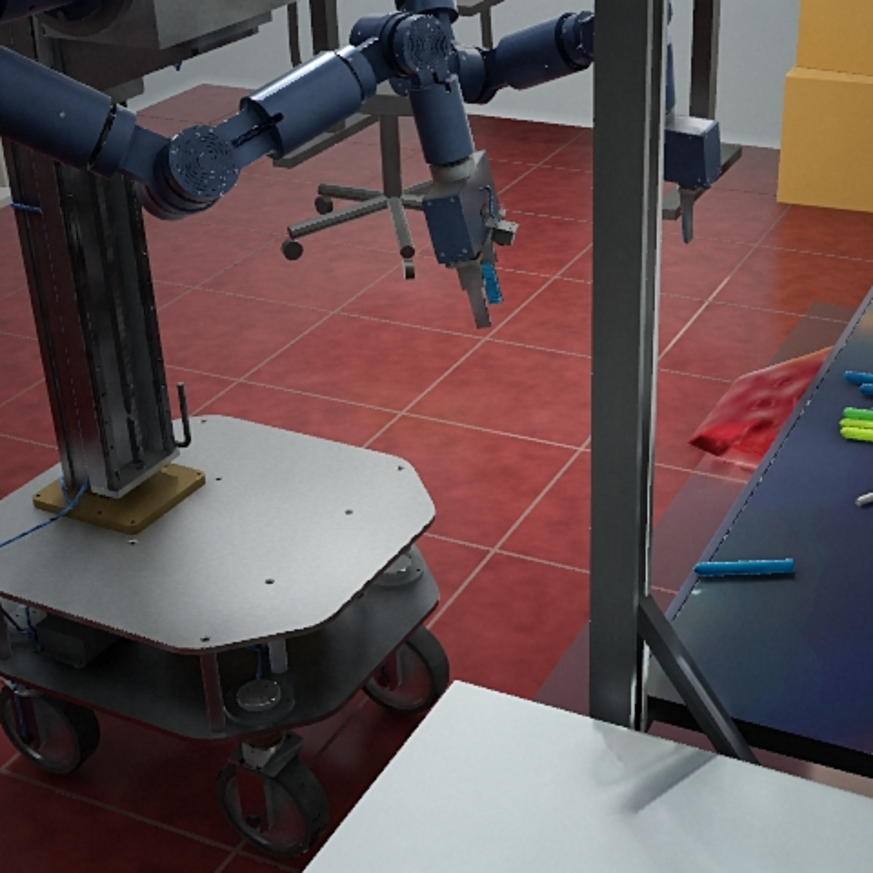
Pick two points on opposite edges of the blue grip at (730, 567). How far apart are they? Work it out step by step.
Physical size ≈ 9.7 cm
Endpoints: (693, 569), (794, 565)
Apparent size = √((794 - 693)² + (569 - 565)²) = 101 px
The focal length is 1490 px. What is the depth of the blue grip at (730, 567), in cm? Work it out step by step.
Distance from the camera = focal length · physical size / apparent size = 1490 · 9.7 / 101 = 143.1 cm
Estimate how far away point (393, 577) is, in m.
2.204
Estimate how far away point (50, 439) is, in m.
3.187
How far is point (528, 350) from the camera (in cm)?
354.3
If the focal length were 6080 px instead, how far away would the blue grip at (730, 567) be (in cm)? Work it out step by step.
Distance from the camera = focal length · physical size / apparent size = 6080 · 9.7 / 101 = 583.9 cm
